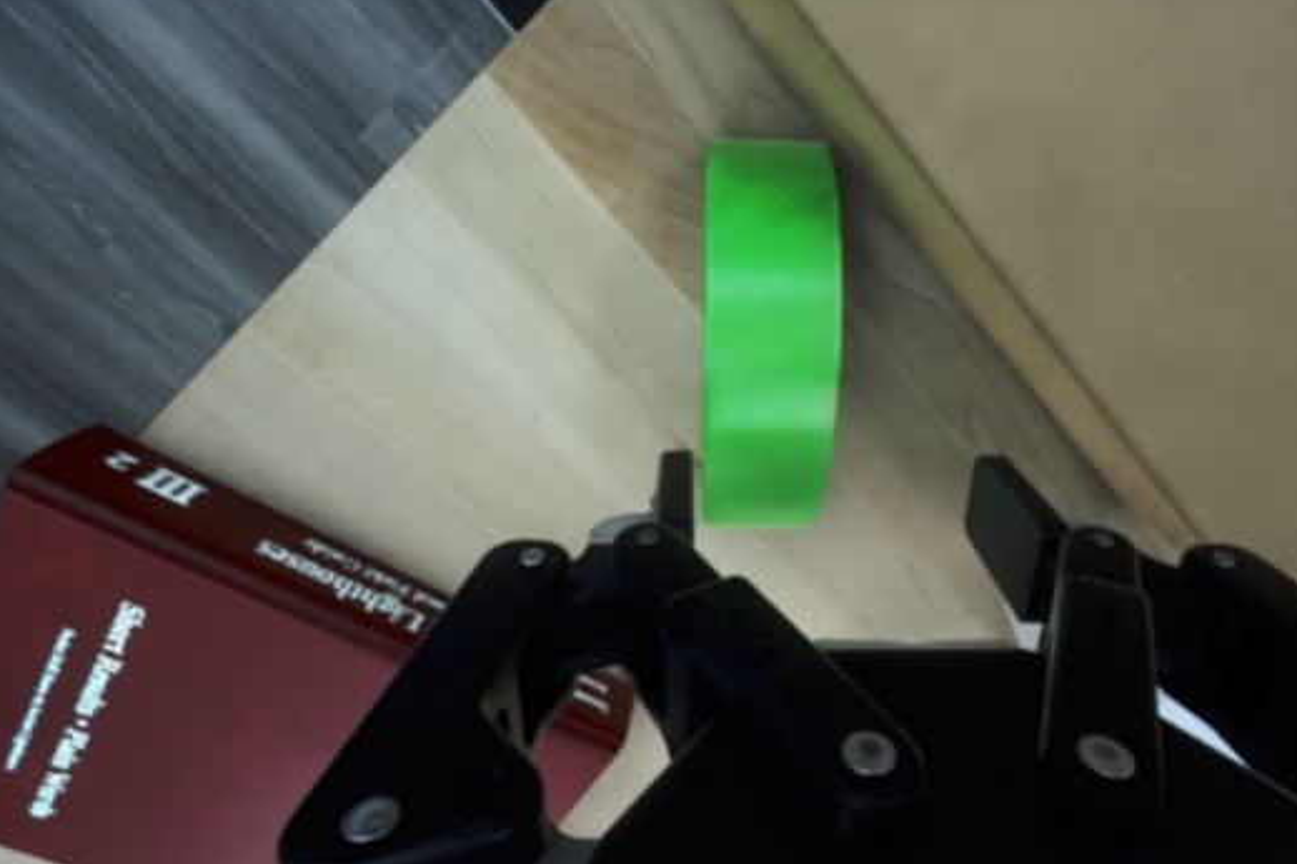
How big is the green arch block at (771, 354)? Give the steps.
Physical size ~ 12.9 cm
Edge pixels: (769, 527), (774, 140)
Size in the image = sqrt((774 - 769)**2 + (527 - 140)**2) = 387 px
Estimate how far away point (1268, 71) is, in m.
0.165
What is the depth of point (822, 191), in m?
0.213
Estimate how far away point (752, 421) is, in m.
0.210
